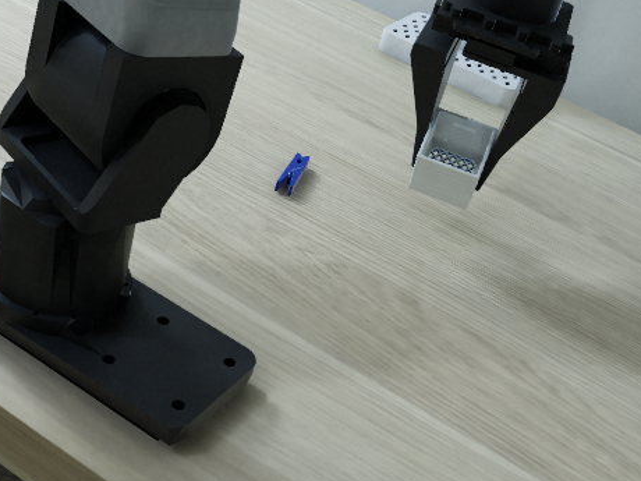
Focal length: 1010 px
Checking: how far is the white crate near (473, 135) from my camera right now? About 621 mm.
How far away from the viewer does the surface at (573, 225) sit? About 708 mm.
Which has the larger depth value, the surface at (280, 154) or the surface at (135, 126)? The surface at (280, 154).
